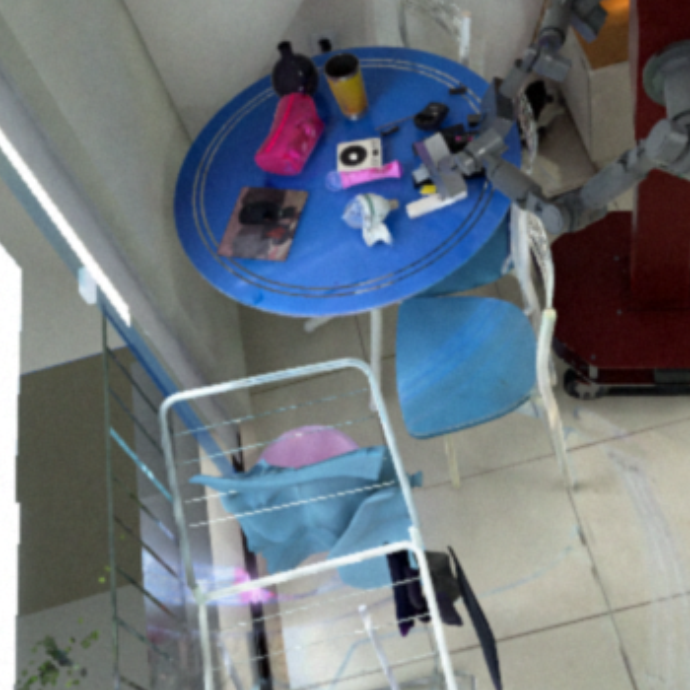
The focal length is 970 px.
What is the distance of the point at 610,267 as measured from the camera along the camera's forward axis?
8.674 feet

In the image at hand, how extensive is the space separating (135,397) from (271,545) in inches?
42.22

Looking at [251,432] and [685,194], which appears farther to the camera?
[251,432]

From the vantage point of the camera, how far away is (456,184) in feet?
7.111

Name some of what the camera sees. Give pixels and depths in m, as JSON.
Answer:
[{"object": "white toy stove", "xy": [349, 150], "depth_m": 2.417}, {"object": "pink bag", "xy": [290, 158], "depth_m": 2.400}, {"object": "clothes drying rack", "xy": [166, 403], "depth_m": 2.004}, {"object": "chair", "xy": [444, 359], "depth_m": 2.416}]

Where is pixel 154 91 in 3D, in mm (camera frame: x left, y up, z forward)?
(567, 754, 2844)

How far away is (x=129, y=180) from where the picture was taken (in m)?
2.278

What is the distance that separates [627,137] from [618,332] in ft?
2.442

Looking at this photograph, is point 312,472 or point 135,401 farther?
point 135,401

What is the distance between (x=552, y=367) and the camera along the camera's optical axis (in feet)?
9.091

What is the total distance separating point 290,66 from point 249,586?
132.3cm

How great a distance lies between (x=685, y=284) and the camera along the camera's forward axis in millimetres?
2462

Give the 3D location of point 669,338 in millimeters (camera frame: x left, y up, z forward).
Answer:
(-835, 18, 2493)

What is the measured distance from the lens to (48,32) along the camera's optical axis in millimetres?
1946

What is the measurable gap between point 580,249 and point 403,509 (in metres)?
1.050

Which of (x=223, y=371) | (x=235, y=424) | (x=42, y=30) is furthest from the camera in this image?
(x=235, y=424)

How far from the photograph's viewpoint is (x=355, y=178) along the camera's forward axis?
2.351m

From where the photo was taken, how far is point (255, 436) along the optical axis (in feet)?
9.756
